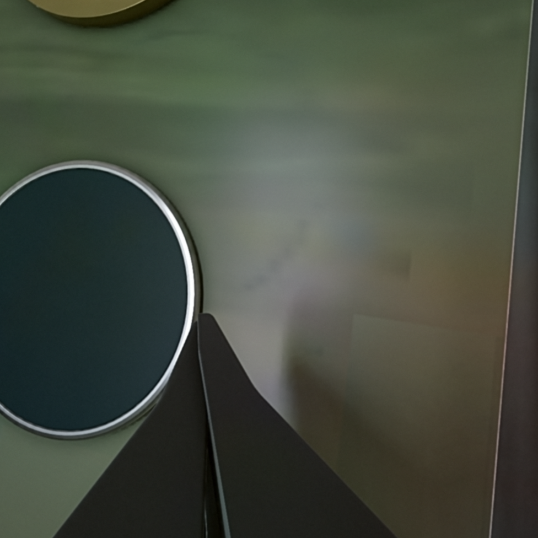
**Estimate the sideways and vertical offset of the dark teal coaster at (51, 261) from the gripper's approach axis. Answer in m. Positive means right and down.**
-0.058, 0.033

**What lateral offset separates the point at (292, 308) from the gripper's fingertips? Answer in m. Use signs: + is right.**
0.031

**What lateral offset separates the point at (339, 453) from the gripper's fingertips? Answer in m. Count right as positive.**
0.043

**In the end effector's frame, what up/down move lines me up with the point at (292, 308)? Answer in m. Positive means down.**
0.031

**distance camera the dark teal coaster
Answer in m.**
0.194

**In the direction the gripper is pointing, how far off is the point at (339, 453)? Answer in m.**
0.011

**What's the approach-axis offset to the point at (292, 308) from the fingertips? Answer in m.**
0.044

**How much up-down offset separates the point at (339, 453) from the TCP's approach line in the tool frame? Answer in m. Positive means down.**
0.063

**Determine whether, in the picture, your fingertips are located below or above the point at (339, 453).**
above

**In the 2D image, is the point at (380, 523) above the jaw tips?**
no

